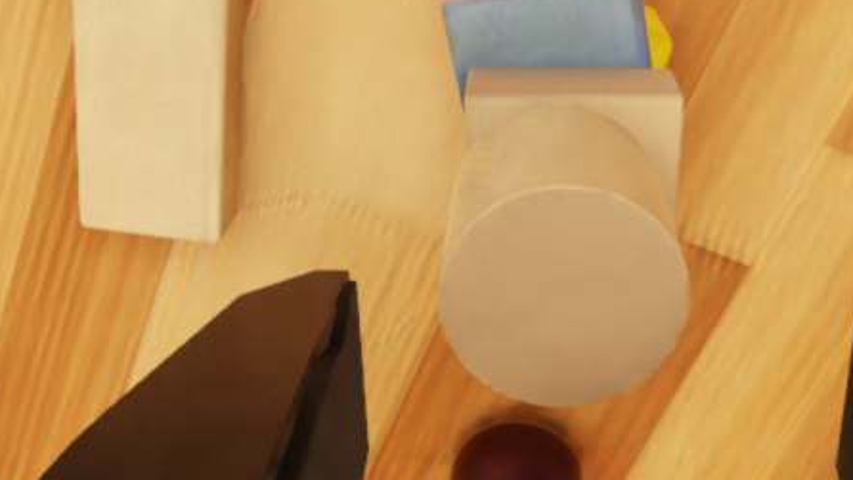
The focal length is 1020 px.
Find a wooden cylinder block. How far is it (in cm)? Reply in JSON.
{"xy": [551, 197], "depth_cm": 11.2}
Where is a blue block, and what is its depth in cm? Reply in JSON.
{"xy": [505, 29], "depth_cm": 14.9}
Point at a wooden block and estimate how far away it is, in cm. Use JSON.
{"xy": [658, 129], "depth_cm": 14.0}
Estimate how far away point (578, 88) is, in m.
0.141
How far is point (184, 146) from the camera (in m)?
0.201
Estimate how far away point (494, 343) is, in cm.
12.0
